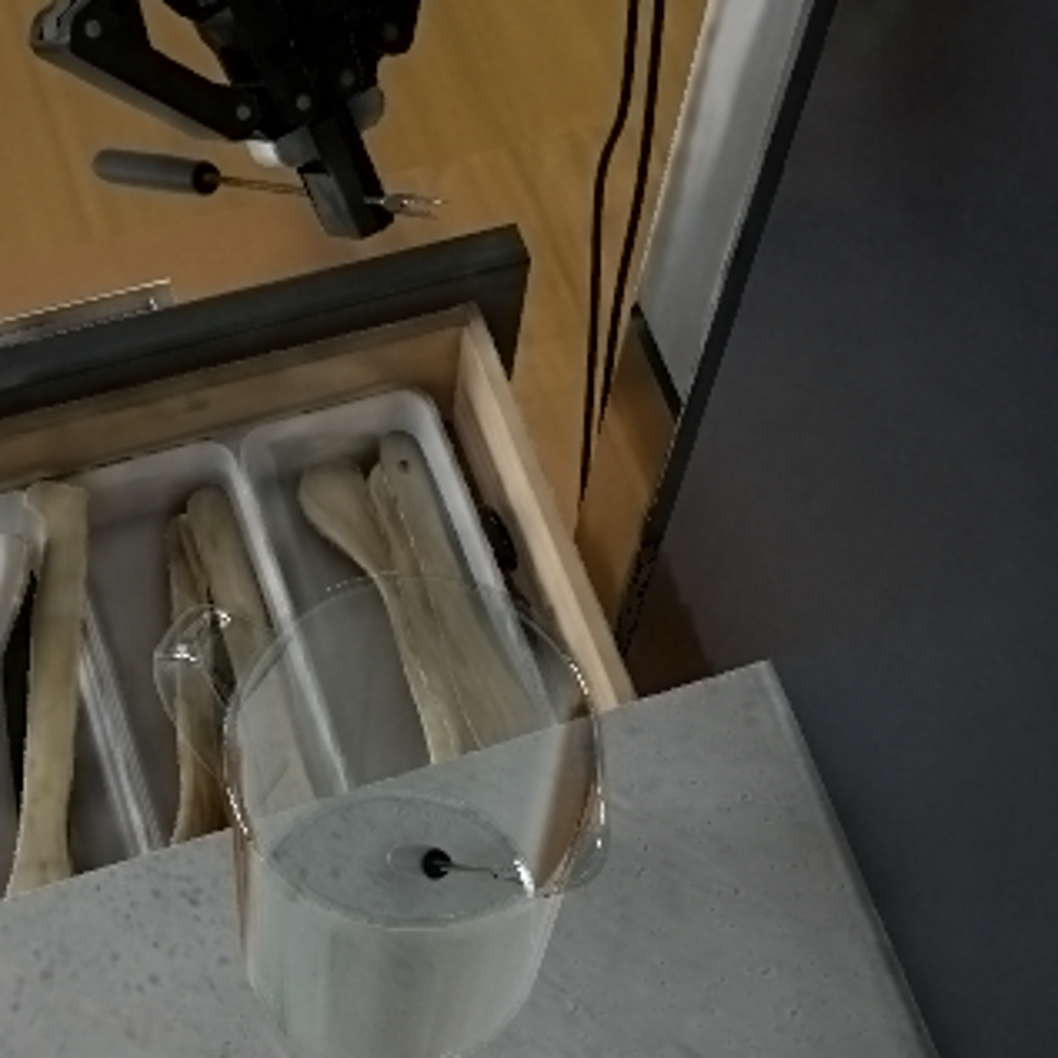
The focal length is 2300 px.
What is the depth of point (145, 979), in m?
0.863
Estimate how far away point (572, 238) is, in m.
2.128
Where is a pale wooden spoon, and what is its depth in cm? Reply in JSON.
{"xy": [51, 585], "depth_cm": 104.8}
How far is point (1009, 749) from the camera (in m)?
0.749
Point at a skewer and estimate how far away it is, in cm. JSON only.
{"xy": [131, 168], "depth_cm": 76.5}
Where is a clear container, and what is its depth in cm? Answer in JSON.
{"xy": [358, 949], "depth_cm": 71.3}
